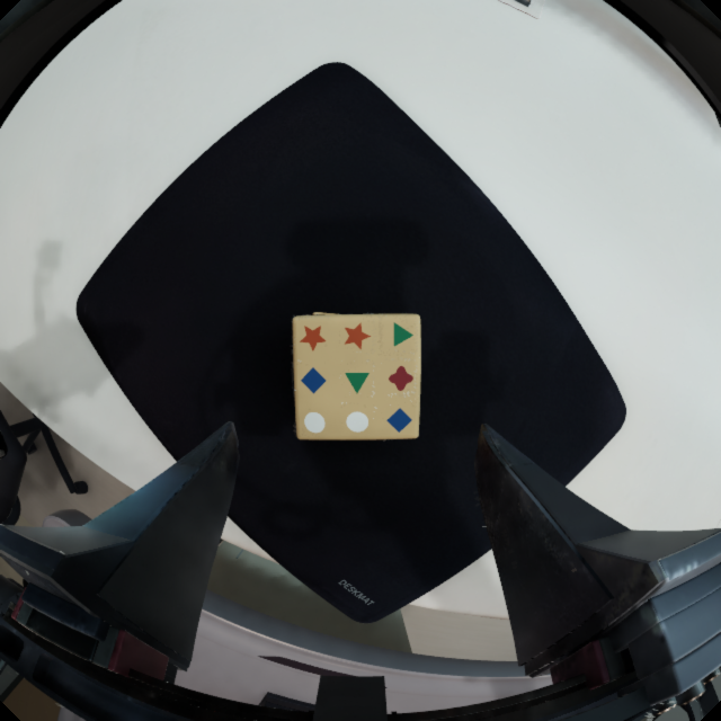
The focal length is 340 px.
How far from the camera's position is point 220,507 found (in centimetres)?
8.9

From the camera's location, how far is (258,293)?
0.667 ft

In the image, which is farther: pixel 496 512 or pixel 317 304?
pixel 317 304

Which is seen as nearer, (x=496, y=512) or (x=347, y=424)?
(x=496, y=512)

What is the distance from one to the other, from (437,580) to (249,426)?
0.186 meters

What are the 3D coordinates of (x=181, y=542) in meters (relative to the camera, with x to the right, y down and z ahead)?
(-0.044, 0.045, 0.068)

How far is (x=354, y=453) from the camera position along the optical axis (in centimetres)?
21.4

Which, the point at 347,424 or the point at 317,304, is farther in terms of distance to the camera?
the point at 317,304

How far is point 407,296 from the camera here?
20.4 centimetres

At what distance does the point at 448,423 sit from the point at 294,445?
10.0 cm

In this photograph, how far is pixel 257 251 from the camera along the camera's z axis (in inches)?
7.90

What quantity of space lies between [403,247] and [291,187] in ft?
0.269

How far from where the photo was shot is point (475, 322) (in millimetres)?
205

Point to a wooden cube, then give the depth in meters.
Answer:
(367,361), 0.150 meters

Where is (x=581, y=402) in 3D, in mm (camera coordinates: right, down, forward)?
(160, 30, 210)

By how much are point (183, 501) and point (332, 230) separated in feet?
0.572

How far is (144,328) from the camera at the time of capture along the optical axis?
20.5 centimetres

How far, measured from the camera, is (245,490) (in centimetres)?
21.7
